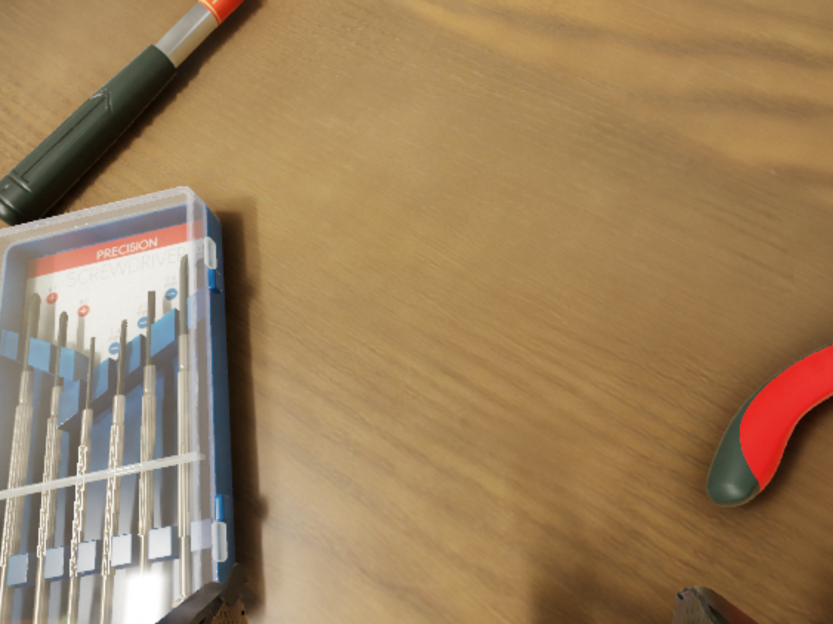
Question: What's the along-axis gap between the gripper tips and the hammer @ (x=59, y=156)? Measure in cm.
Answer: About 15.0cm along the axis.

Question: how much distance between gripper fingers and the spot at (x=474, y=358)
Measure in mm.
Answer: My estimate: 93mm.

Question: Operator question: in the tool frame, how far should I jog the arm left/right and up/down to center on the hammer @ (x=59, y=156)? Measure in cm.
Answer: Shift 13.4cm left and 5.0cm up.

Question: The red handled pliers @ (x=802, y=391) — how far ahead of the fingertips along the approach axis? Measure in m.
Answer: Estimated 0.063m.

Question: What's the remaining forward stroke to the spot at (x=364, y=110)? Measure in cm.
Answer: It's 16.1cm.

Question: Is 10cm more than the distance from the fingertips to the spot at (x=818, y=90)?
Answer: Nope.

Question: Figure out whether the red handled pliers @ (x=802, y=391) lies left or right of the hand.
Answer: Looks like right.

